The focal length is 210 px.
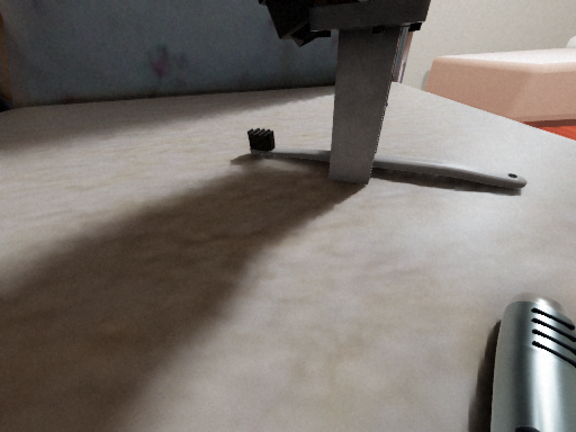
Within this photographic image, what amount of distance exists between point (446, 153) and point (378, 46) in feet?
0.343

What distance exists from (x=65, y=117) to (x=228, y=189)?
0.376m

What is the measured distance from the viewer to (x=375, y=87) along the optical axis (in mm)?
95

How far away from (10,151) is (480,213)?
38.5cm

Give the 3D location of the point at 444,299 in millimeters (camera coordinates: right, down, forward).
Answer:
(51, 27, 69)

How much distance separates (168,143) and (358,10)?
19.1cm

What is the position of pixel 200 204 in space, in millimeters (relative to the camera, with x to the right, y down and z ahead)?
(-49, -7, 119)

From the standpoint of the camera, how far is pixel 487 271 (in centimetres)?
7.6

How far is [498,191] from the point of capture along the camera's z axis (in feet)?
0.372

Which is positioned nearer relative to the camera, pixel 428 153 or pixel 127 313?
pixel 127 313

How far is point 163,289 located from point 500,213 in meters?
0.149

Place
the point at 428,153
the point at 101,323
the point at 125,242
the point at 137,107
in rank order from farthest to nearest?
the point at 137,107, the point at 428,153, the point at 125,242, the point at 101,323

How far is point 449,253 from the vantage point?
83mm

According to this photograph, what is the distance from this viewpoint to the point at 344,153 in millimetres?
120

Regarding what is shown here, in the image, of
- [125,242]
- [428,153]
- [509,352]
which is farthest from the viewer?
[428,153]

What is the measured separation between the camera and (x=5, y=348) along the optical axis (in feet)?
0.212

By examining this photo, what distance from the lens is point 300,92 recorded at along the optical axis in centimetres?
37.6

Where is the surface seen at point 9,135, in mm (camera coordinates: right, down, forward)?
(-334, -97, 256)

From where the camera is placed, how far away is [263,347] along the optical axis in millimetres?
61

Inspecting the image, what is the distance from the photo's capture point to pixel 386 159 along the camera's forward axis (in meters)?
0.132

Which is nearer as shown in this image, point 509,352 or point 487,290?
point 509,352

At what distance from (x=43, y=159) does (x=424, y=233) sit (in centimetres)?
29.7

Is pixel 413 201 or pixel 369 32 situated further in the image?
pixel 413 201
